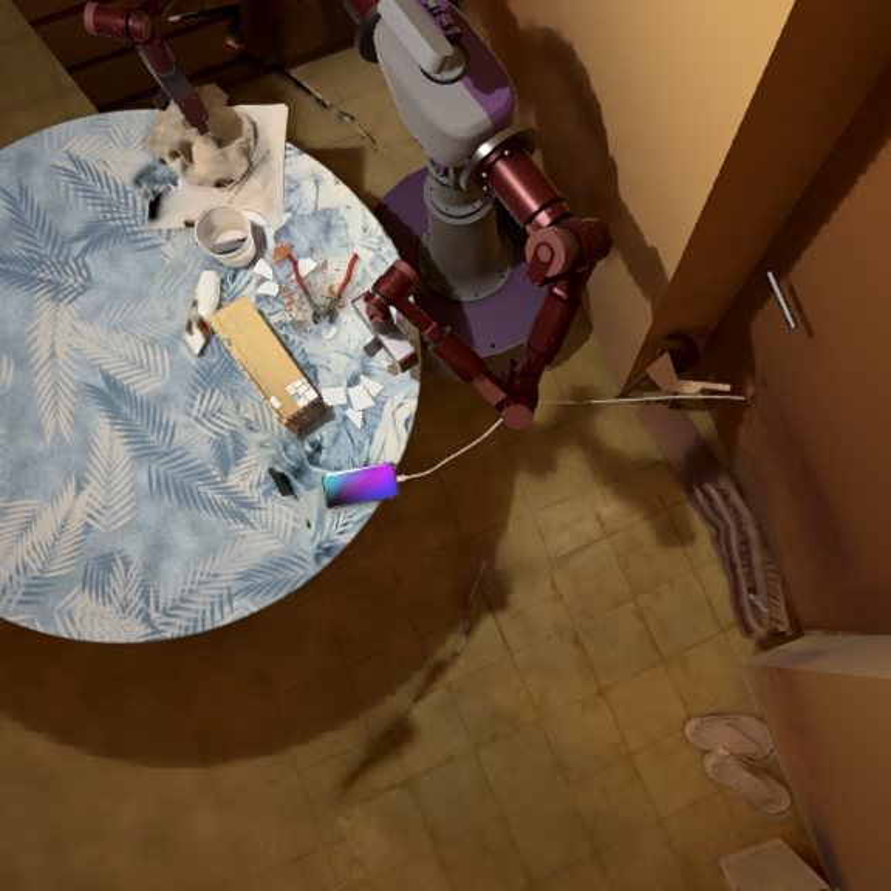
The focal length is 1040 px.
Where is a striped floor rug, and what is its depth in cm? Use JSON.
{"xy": [673, 427], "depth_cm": 302.8}
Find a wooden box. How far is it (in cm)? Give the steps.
Position in the image: (240, 334)
Edge pixels: (225, 306), (307, 422)
Span in pixels = √((307 - 225)² + (422 - 306)²) = 142 px
True span ≈ 29.0 cm
Depth = focal length · true span / span in pixels = 1040 · 29.0 / 142 = 212.4 cm
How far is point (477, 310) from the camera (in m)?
2.75
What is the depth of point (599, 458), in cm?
301.5
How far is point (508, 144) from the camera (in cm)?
186.1
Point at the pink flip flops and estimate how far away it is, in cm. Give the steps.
Position in the image: (733, 743)
Edge pixels: (716, 711), (766, 812)
Span in pixels = √((766 - 716)² + (812 - 711)²) = 113 px
True span ≈ 30.1 cm
Depth = focal length · true span / span in pixels = 1040 · 30.1 / 113 = 277.0 cm
